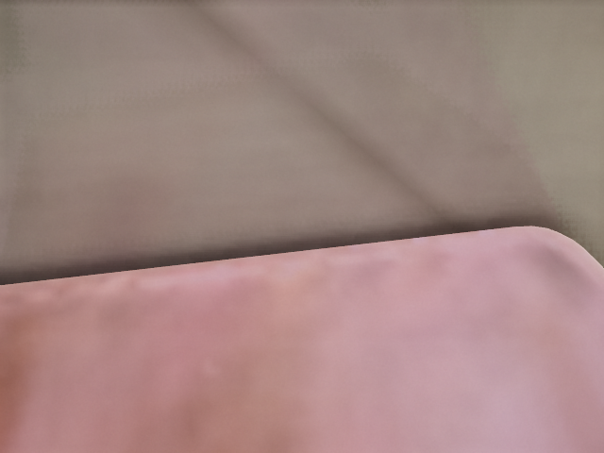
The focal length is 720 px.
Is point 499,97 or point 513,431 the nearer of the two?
point 513,431

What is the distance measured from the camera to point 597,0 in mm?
103

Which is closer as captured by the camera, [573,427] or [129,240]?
[573,427]

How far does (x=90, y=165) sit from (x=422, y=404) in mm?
56

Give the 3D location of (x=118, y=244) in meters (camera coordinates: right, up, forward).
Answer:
(-0.029, -0.003, 0.114)

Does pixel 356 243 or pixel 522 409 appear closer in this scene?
pixel 522 409

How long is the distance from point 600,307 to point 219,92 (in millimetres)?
65

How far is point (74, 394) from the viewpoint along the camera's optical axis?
0.303ft

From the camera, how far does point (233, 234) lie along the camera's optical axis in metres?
0.118

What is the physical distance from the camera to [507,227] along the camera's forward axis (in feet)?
0.414

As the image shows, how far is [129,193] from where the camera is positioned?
4.24 inches

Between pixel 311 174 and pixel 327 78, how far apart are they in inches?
0.67

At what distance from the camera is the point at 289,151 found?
0.109m

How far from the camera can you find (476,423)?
9.1 centimetres

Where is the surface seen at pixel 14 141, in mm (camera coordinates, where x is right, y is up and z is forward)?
(-39, 12, 98)

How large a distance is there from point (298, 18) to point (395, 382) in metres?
0.050

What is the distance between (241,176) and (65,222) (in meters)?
0.027

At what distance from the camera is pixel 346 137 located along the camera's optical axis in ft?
0.359

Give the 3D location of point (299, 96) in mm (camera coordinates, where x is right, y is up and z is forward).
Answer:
(0, 18, 103)

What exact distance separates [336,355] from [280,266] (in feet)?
0.066

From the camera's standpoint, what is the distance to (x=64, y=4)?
86 millimetres
